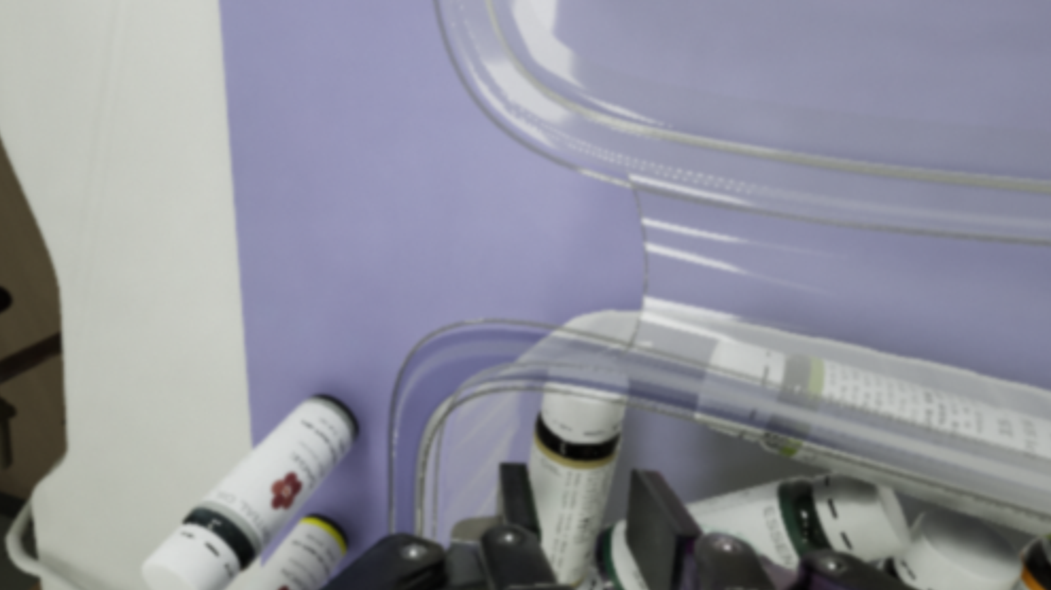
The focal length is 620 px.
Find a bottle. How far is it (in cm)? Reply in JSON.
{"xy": [255, 482], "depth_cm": 18.6}
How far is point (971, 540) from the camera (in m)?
0.15
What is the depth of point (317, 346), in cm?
21.4
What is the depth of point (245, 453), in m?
0.27
